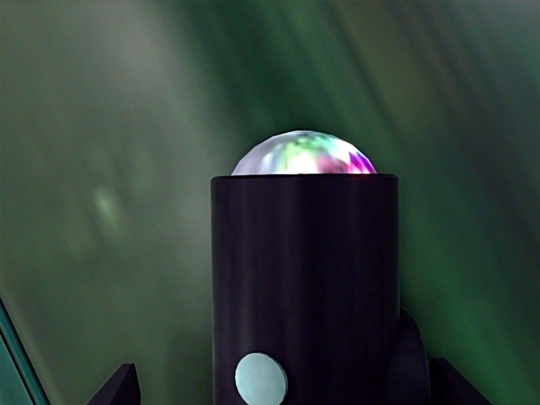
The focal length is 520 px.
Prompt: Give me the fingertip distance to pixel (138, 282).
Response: Distance is 5.1 cm.

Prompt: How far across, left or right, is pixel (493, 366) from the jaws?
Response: Close to 5.7 cm right.

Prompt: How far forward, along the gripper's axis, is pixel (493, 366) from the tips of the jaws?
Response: Something like 0.6 cm.

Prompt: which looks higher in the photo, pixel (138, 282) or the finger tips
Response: In the photo, pixel (138, 282) appears higher than the finger tips.

